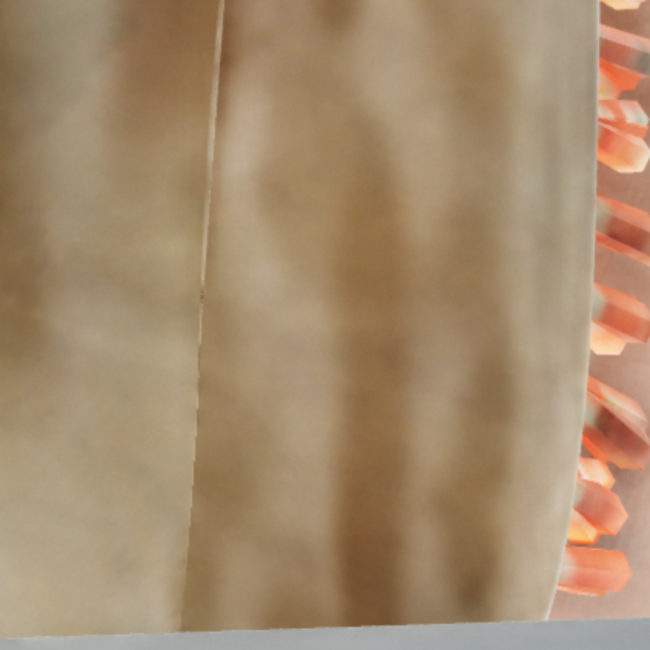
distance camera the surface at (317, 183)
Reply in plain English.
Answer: That's 9.0 cm.
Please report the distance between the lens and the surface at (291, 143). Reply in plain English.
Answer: 9.1 cm from the camera.
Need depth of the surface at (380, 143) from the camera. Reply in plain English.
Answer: Depth: 8.9 cm.
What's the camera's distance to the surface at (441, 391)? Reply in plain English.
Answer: Around 8.7 cm.
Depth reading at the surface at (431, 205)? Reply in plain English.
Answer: That's 8.8 cm.
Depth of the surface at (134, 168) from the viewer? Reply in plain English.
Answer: The surface at (134, 168) sits about 9.2 cm away.
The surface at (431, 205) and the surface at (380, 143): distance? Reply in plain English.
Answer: approx 0.7 cm
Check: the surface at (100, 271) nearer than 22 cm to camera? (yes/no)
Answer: yes
